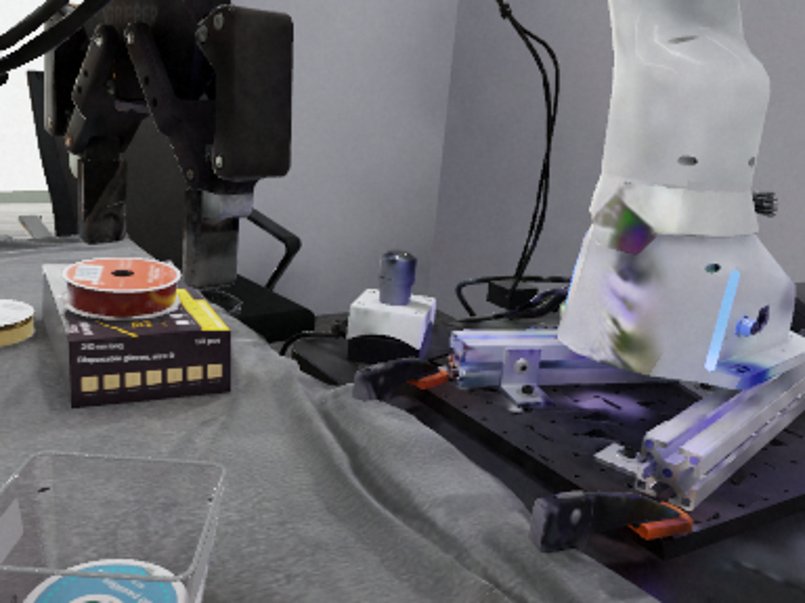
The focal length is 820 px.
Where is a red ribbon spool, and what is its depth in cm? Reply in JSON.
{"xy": [122, 281], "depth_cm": 70.0}
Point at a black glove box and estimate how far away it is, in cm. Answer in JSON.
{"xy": [114, 373], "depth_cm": 65.8}
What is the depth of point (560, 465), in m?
0.59
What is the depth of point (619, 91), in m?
0.61
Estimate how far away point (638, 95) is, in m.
0.59
